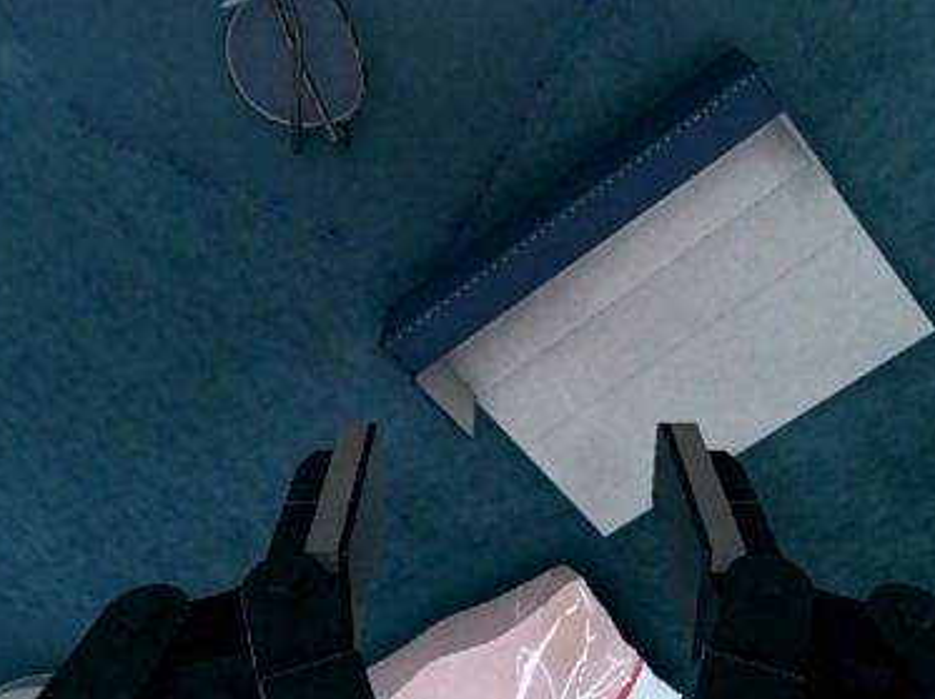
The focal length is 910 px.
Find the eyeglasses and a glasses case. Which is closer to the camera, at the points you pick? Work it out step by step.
Eyeglasses: pixel (289, 66), depth ≈ 30.2 cm
Glasses case: pixel (720, 336), depth ≈ 33.6 cm
Depths: 30.2 < 33.6
Answer: eyeglasses
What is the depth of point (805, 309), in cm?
33.1
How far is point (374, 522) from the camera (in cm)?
16.6
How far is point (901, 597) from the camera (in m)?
0.125
